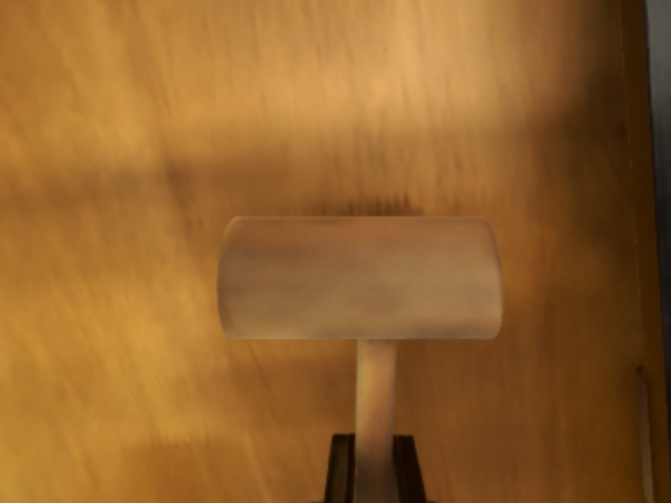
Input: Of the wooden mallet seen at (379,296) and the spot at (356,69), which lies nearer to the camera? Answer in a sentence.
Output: The wooden mallet seen at (379,296) is nearer the lens.
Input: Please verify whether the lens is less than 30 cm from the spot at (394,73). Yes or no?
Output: yes
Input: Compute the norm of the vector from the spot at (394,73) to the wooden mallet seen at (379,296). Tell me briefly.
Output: 9 cm or so.
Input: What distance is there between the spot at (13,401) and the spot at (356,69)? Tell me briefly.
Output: Around 18 cm.
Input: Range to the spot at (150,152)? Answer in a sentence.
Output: It's roughly 18 cm from the lens.
